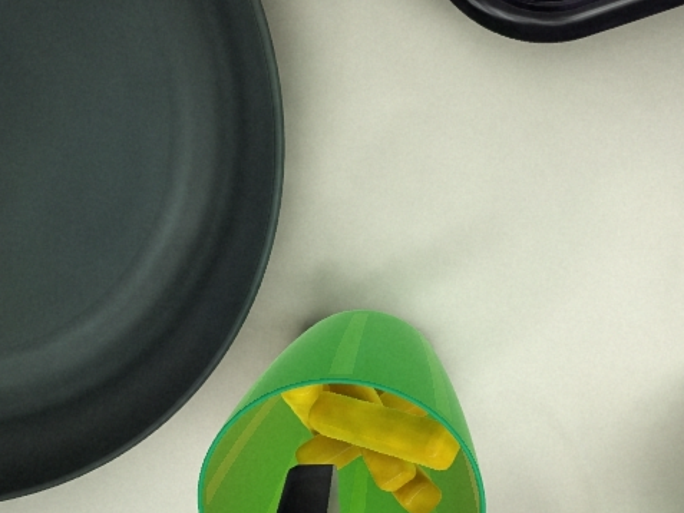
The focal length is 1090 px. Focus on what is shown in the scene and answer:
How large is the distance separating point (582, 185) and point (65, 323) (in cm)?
17.3

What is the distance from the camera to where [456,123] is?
334 mm

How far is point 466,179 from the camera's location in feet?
1.11

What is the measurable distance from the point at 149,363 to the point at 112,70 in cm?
9.3

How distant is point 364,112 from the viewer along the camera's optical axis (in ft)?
1.10

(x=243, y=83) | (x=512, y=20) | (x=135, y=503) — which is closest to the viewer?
(x=512, y=20)

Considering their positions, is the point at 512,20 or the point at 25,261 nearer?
the point at 512,20

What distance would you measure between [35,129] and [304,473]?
0.722 ft

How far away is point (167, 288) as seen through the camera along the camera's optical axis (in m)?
0.35

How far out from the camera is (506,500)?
0.38 m

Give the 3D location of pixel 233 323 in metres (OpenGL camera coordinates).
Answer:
(-0.032, -0.020, -0.323)

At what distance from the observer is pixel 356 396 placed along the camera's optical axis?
0.33 metres

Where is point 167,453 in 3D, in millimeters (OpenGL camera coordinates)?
(-61, -69, -384)

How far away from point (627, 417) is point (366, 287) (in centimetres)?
9.9

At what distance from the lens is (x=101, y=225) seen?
1.148ft

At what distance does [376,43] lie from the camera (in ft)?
1.08

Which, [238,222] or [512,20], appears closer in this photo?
[512,20]

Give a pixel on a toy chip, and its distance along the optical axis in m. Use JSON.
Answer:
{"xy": [370, 429], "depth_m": 0.308}
